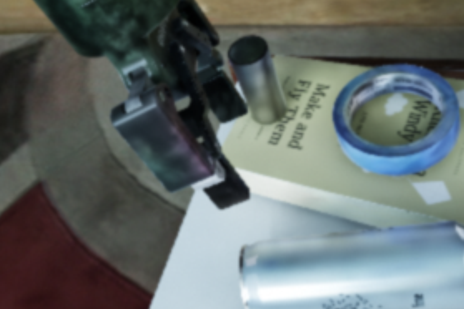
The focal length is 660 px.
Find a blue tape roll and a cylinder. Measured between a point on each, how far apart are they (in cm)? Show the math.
Blue tape roll: at (424, 155), depth ≈ 48.1 cm
Cylinder: at (273, 102), depth ≈ 55.6 cm
Gap across the image ≈ 10.7 cm
Depth gap = 55.6 − 48.1 = 7.5 cm
Straight-line distance = √(gap across the image² + depth gap²) = √(10.7² + 7.5²) = 13.1 cm
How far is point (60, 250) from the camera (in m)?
1.100
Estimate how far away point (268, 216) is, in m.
0.547
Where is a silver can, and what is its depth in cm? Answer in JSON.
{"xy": [389, 271], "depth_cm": 42.7}
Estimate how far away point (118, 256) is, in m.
1.055
